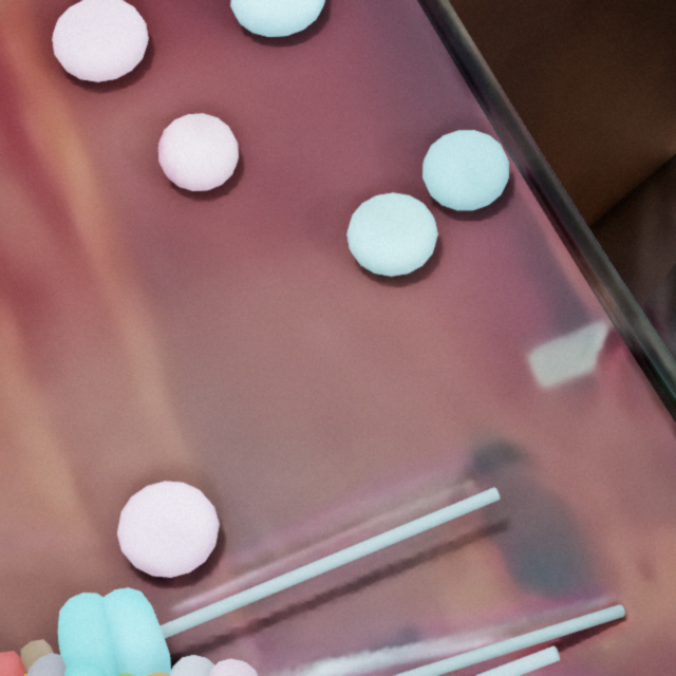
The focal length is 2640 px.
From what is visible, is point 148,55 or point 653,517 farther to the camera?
point 148,55

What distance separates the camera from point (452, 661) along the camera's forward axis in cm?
61.5

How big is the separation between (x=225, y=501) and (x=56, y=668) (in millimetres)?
71

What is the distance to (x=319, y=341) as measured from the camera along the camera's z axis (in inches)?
26.76

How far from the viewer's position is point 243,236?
69.8cm

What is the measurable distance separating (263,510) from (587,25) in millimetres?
656

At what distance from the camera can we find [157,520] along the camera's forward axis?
0.642 meters

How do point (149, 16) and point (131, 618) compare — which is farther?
point (149, 16)

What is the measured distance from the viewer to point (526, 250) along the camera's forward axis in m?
0.690

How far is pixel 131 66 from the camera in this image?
0.722 m

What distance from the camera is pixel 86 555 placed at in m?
0.652

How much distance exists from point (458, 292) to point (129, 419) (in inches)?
3.60

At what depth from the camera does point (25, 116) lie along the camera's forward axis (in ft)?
2.374

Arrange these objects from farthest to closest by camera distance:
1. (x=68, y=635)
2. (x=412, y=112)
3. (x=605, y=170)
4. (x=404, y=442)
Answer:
1. (x=605, y=170)
2. (x=412, y=112)
3. (x=404, y=442)
4. (x=68, y=635)

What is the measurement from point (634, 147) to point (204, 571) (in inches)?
31.86

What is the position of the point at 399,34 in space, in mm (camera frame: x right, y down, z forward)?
(17, -84, 730)

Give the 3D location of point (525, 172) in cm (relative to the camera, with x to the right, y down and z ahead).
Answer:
(4.9, -4.4, 69.8)
